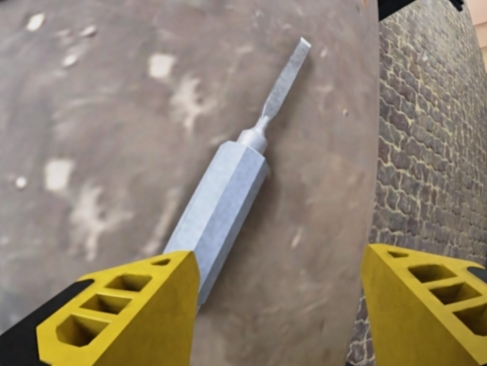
**Question:** From the camera's perspective on the wrist, up or down to point at the point at column 186, row 1?
(A) down
(B) up
**Answer:** (B)

**Question:** If the end effector travels 1.5 inches straight along where it's pointed, does it stop short of the chisel?
(A) Yes
(B) No
**Answer:** (A)

**Question:** To get my fingers lined up with the chisel, which way and how far do I move sideways?
**Answer:** left: 0.7 inches

